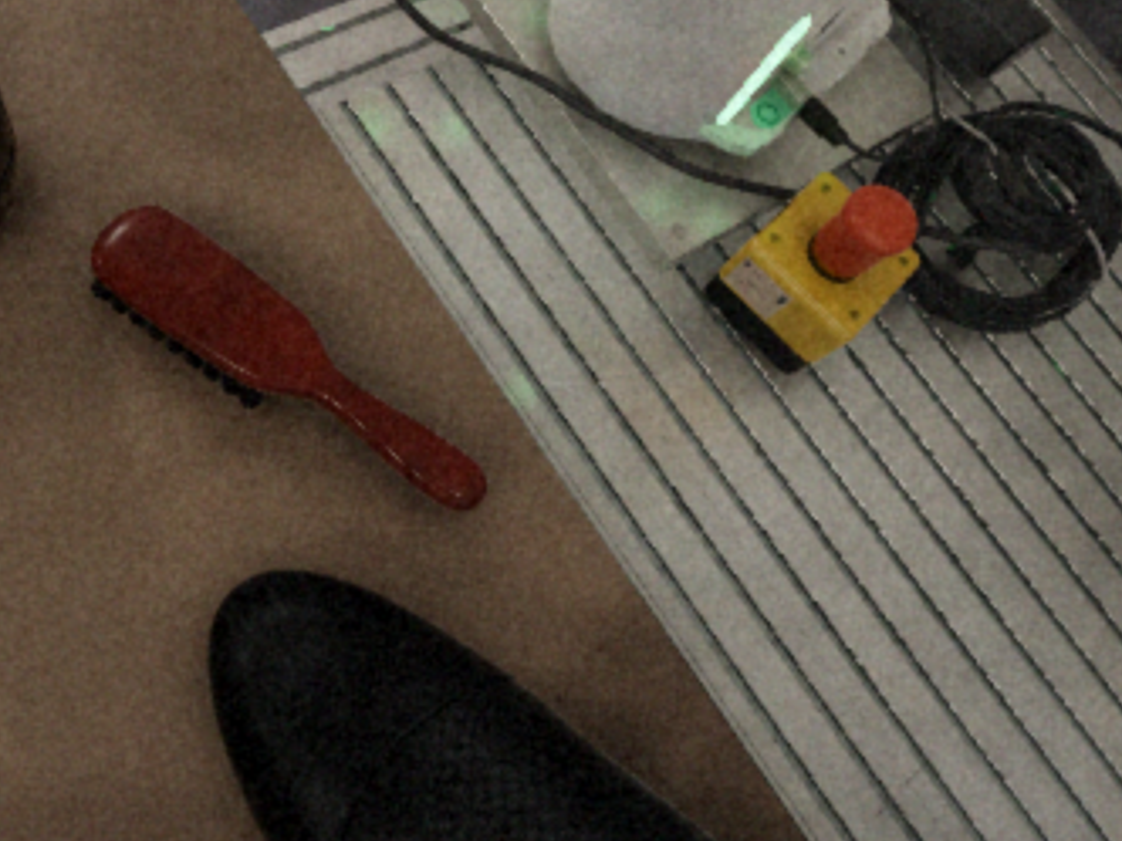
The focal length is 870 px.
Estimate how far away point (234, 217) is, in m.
0.322
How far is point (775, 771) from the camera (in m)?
0.430
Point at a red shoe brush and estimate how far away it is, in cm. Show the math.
Position in the image: (278, 352)
Endpoints: (103, 229), (476, 506)
Size in pixels = sqrt((476 - 103)**2 + (506 - 229)**2) = 465 px
Physical size ~ 14.9 cm
Depth = focal length * physical size / size in pixels = 870 * 14.9 / 465 = 27.9 cm
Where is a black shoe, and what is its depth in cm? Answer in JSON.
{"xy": [424, 802], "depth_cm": 22.7}
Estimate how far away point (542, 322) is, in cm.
48.3
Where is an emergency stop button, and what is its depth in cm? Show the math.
Position in the image: (792, 288)
Endpoints: (748, 340), (896, 192)
Size in pixels = sqrt((896 - 748)**2 + (340 - 192)**2) = 209 px
Physical size ~ 10.9 cm
Depth = focal length * physical size / size in pixels = 870 * 10.9 / 209 = 45.4 cm
